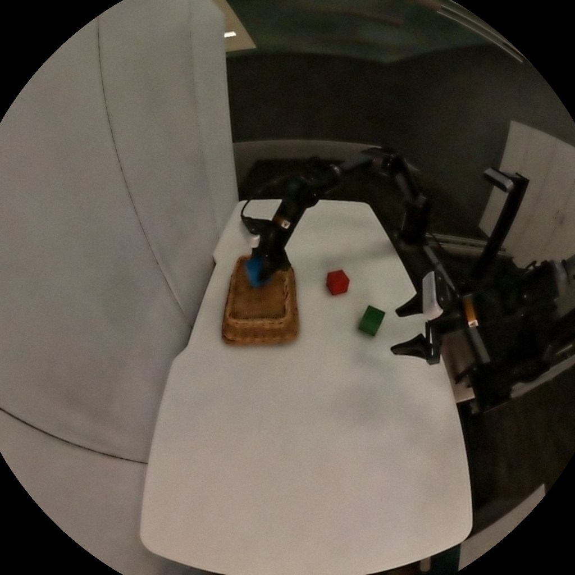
Estimate how far the brown wicker basket located at 267,293 lies from the surface at 346,398 in the physical scene. Best guess: 31.7 centimetres.
Check whether the distance from the camera to the brown wicker basket located at 267,293 exceeds 20 centimetres. Yep.
From this vantage point, how far off is the red cube located at 340,281? 62.6 centimetres or so.
How far away does the green cube located at 375,315 sit from the point where this was shot? Looks like 53.8 centimetres.
Is the surface at 199,455 less than 20 centimetres from the camera? Nope.
